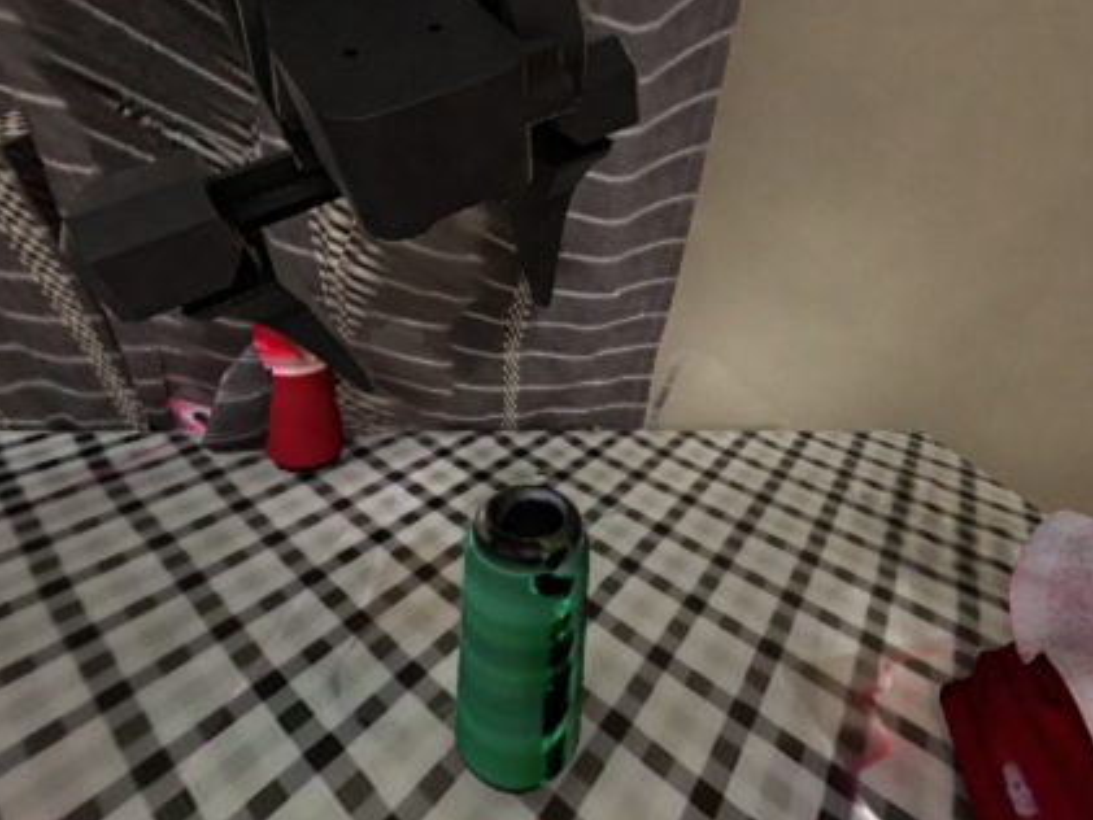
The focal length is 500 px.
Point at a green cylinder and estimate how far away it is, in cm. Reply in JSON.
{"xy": [520, 541], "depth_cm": 14.1}
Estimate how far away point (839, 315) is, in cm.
42.7
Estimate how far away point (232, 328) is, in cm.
35.3
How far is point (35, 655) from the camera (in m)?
0.21
